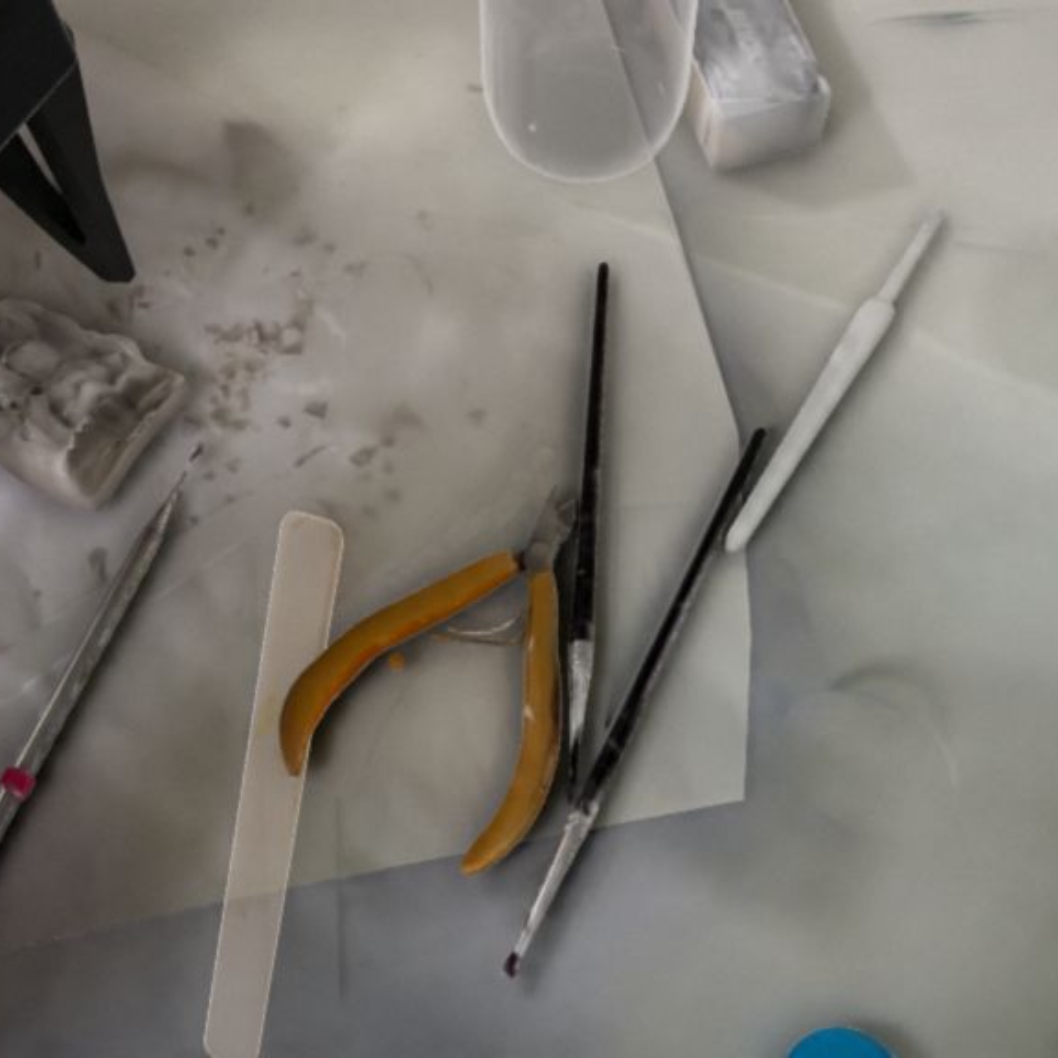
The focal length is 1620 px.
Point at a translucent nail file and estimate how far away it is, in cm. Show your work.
Location: (265, 895)
Edge pixels: (242, 782), (301, 791)
Apparent size = sqrt((301 - 242)^2 + (791 - 782)^2) = 60 px
Physical size ≈ 1.5 cm
Depth = focal length * physical size / apparent size = 1620 * 1.5 / 60 = 40.5 cm
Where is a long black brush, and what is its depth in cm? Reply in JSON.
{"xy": [564, 849], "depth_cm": 40.3}
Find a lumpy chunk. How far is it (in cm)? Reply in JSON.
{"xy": [15, 377], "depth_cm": 44.6}
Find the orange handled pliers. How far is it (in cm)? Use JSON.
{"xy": [371, 638], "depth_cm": 42.3}
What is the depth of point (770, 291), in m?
0.484
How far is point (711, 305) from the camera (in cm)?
48.2
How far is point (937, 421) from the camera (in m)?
0.465
